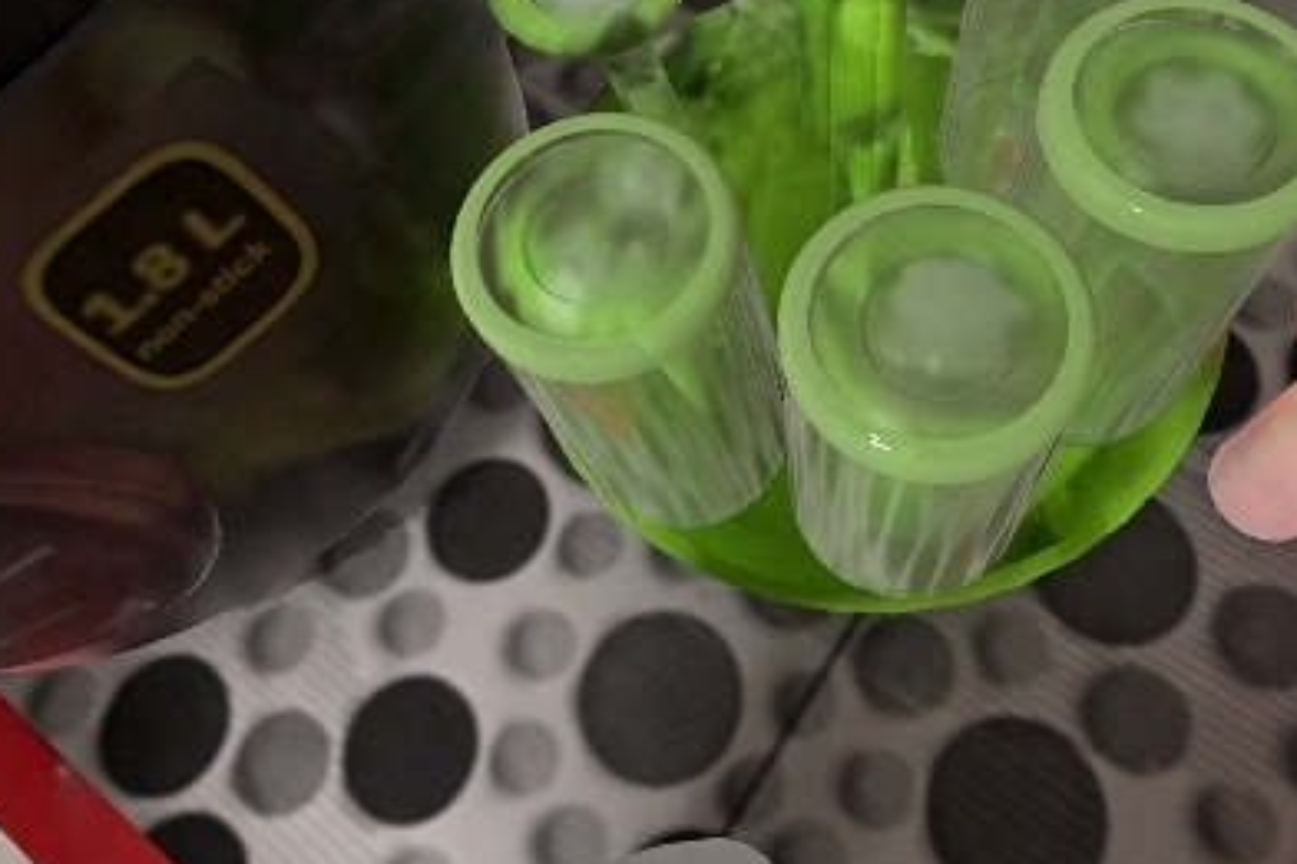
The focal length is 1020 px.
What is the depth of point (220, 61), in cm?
15.6
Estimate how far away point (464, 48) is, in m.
0.236
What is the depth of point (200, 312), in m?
0.176
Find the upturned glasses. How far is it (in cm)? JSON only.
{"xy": [934, 481], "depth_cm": 16.0}
